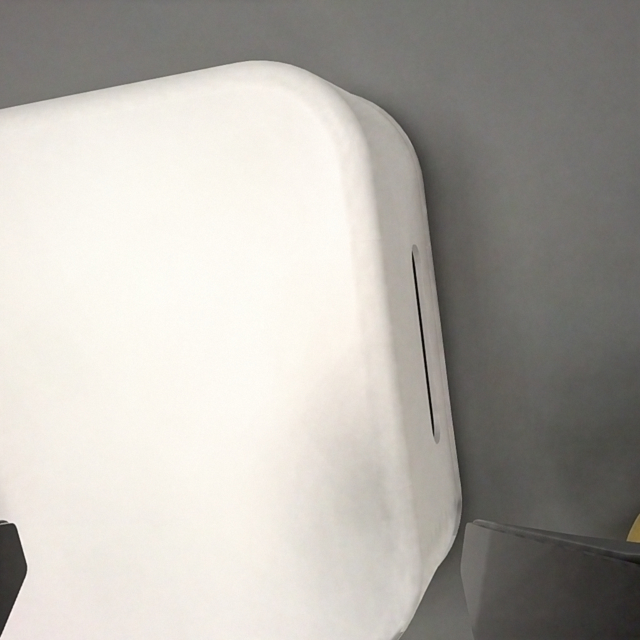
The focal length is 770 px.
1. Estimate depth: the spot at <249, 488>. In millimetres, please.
223 millimetres.
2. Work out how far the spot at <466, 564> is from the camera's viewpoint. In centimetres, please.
12.7 centimetres.
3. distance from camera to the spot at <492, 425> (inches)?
11.8 inches.
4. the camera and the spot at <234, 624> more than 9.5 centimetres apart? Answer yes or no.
Yes.
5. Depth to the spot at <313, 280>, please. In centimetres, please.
21.4 centimetres.
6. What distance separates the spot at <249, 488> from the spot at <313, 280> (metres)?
0.063 metres.
